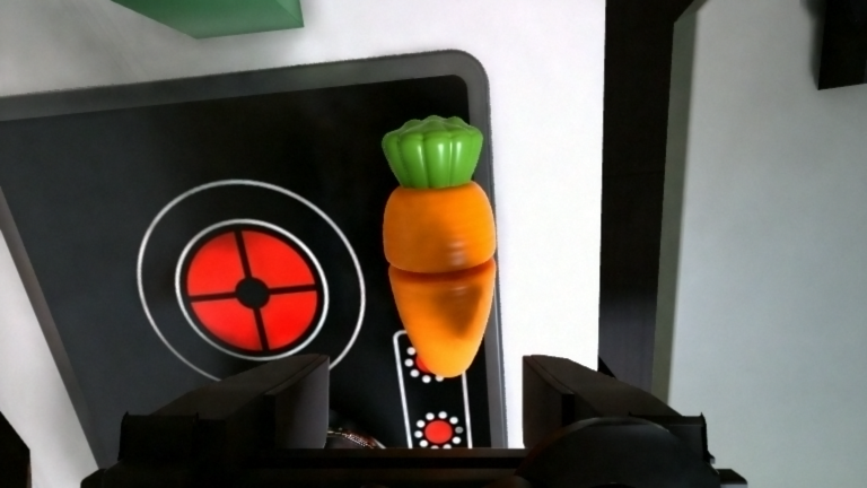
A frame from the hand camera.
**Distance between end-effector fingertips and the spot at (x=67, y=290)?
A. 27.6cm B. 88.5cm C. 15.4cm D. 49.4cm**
C

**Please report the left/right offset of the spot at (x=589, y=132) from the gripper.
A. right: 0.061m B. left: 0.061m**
A

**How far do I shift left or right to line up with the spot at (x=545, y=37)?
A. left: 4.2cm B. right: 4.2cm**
B

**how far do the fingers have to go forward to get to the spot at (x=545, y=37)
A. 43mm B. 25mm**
B

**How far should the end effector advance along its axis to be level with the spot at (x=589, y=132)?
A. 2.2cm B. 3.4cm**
B

